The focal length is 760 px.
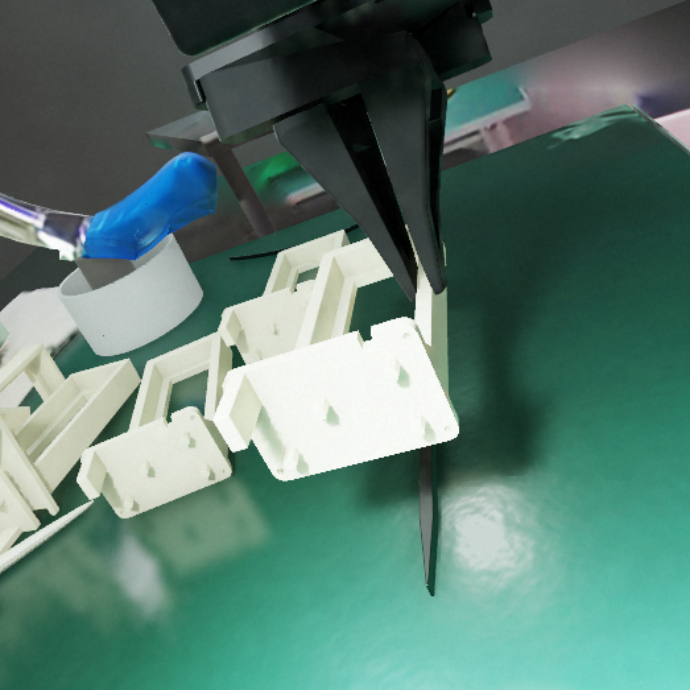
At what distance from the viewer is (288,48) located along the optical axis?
0.238m

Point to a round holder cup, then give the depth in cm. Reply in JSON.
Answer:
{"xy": [145, 297], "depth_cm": 53.0}

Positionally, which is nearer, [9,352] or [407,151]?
[407,151]

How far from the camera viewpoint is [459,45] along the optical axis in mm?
269

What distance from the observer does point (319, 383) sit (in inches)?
8.50

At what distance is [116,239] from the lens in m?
0.500

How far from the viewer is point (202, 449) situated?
35.2 centimetres

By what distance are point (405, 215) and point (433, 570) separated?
0.395ft

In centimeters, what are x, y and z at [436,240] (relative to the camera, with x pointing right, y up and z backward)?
(3.2, 3.7, -26.6)

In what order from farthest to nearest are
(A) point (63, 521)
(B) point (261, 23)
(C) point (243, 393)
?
(A) point (63, 521), (C) point (243, 393), (B) point (261, 23)

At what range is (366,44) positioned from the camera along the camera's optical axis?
234mm

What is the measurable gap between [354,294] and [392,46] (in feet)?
0.392

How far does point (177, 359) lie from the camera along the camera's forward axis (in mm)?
468

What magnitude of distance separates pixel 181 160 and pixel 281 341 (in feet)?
0.457

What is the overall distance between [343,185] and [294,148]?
0.020 meters

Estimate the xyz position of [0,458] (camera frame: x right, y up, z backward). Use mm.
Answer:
(-173, -57, -379)

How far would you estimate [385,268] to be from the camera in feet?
1.081

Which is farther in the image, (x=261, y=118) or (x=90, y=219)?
(x=90, y=219)
